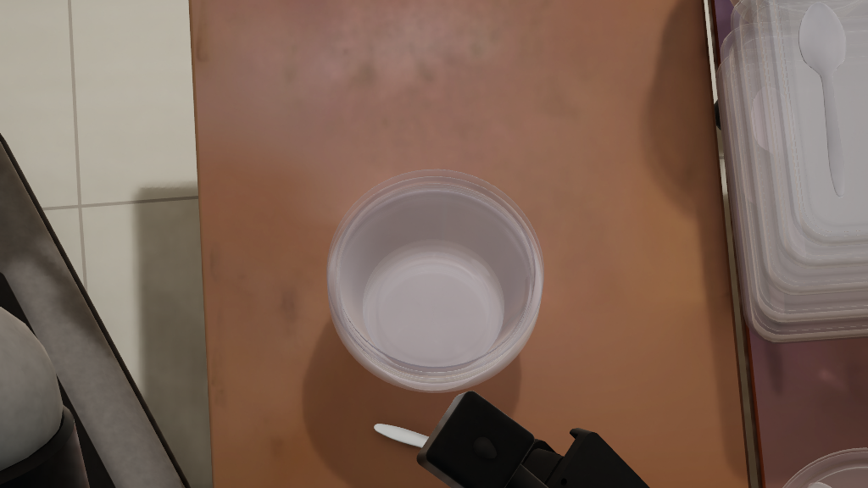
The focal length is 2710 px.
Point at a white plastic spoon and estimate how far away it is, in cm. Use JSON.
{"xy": [397, 431], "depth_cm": 153.0}
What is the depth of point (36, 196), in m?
1.87
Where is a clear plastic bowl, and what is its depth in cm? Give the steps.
Location: (464, 241)
Opposite edges: (326, 272), (543, 272)
Span in the image = 543 - 326 = 217 px
Physical span ~ 11.7 cm
Depth = focal length * physical span / span in the image = 2710 * 11.7 / 217 = 146.1 cm
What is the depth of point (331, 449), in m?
1.53
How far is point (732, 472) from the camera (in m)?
1.53
